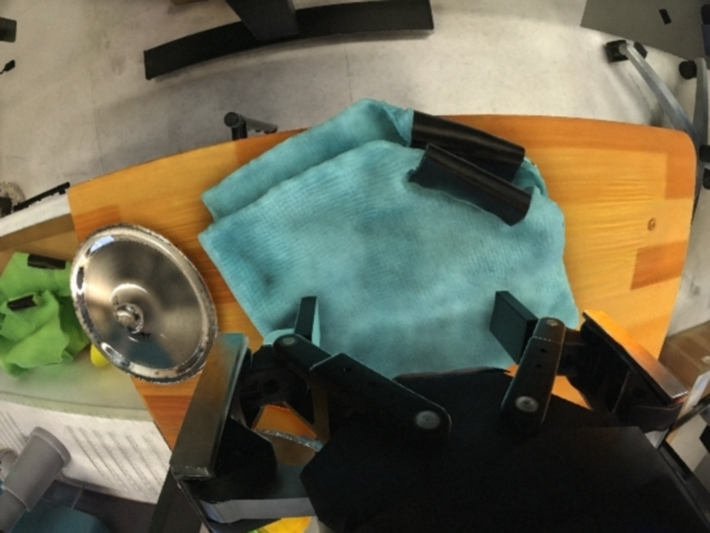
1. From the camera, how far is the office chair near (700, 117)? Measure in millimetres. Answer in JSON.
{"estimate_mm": 522}
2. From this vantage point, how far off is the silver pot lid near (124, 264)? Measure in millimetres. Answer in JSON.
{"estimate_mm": 152}
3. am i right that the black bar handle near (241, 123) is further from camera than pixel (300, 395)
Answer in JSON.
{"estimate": true}
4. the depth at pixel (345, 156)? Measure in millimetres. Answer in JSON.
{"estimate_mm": 125}
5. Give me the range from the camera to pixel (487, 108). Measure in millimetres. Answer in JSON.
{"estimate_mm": 661}
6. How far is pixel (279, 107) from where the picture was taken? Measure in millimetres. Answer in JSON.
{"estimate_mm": 643}
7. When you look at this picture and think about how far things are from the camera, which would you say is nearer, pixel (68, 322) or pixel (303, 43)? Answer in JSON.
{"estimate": "pixel (68, 322)"}
